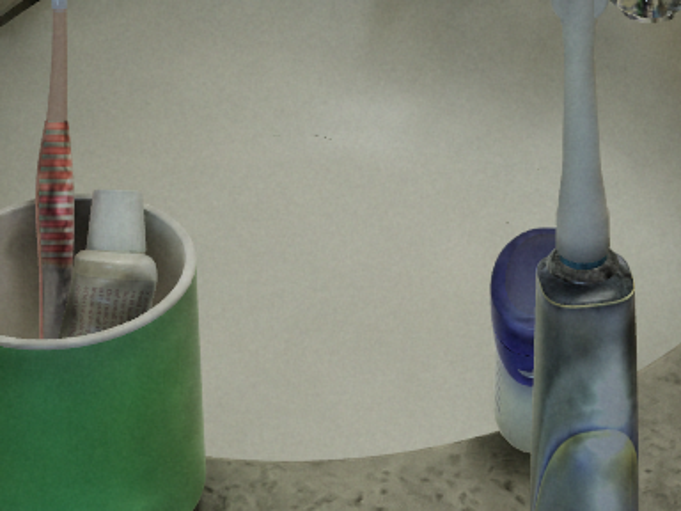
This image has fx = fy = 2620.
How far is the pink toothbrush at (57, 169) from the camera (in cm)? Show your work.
Physical size ≈ 1.0 cm
Endpoints: (37, 169), (72, 169)
Apparent size = 72 - 37 = 35 px
Distance = focal length × physical size / apparent size = 2620 × 1.0 / 35 = 74.9 cm
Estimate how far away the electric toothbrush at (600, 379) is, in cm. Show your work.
Physical size ≈ 2.4 cm
Endpoints: (534, 379), (636, 379)
Apparent size = 636 - 534 = 102 px
Distance = focal length × physical size / apparent size = 2620 × 2.4 / 102 = 61.6 cm
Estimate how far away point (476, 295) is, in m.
1.113
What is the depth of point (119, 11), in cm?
114.7
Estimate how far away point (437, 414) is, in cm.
105.0
